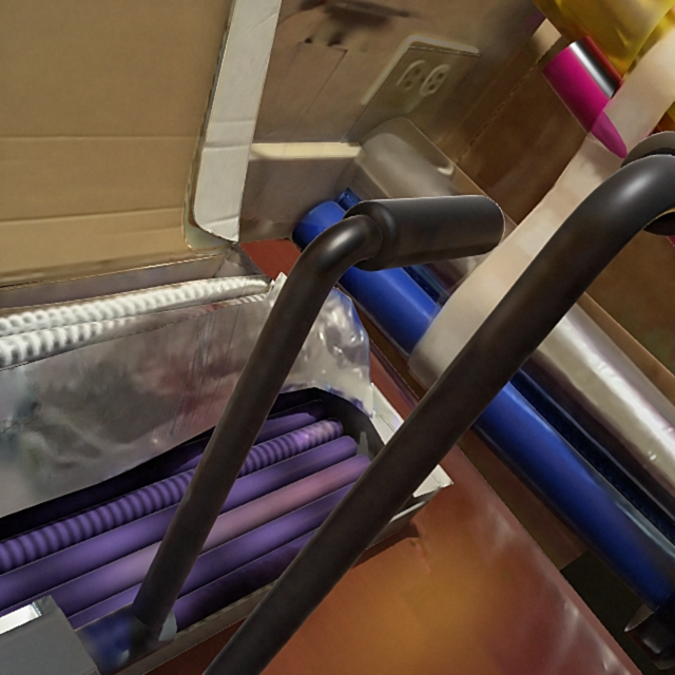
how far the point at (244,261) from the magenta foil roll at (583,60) ~0.293 meters.
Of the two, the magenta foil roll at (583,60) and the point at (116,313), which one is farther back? The magenta foil roll at (583,60).
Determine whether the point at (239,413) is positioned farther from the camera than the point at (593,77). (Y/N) N.
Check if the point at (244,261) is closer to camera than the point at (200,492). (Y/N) N.
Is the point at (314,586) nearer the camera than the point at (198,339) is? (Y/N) Y.
